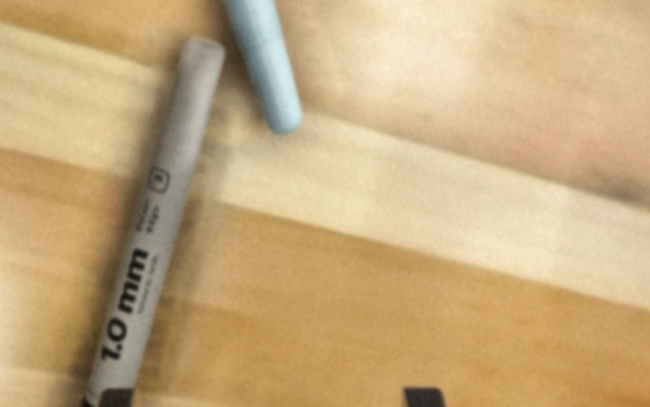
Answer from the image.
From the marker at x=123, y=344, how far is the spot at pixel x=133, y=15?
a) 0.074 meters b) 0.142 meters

a

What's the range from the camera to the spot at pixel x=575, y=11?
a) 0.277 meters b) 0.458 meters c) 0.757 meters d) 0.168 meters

a

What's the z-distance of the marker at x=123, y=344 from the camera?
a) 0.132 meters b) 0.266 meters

b

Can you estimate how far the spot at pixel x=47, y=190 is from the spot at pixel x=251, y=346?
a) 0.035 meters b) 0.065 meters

b

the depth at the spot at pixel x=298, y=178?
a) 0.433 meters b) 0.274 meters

b

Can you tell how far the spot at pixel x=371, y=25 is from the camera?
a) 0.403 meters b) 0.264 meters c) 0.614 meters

b

